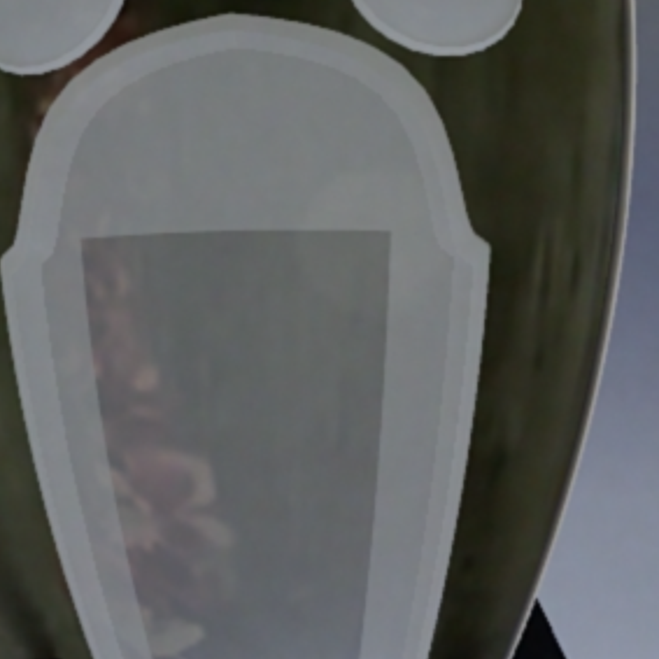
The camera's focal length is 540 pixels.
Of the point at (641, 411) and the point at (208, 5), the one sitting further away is the point at (641, 411).
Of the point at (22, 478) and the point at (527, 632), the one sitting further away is the point at (527, 632).
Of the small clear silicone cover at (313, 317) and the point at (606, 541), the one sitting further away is the point at (606, 541).
